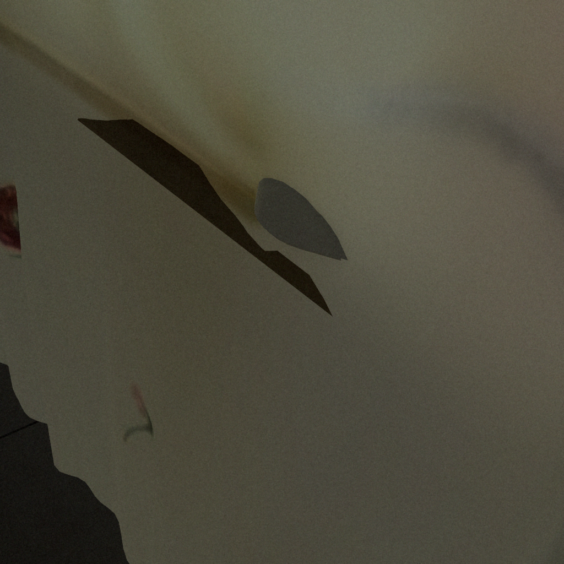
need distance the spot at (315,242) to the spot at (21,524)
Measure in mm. Around 866 millimetres.
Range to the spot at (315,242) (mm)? Around 216 millimetres.
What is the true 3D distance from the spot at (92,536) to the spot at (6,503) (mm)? Around 144 millimetres.
